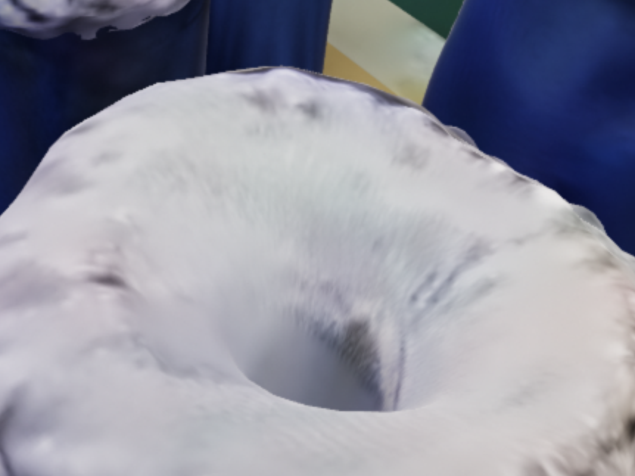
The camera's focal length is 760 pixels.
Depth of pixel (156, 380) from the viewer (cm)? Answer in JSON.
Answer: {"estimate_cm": 7.3}
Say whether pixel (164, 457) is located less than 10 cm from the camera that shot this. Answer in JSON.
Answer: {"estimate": true}
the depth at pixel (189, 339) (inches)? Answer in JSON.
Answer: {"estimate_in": 3.3}
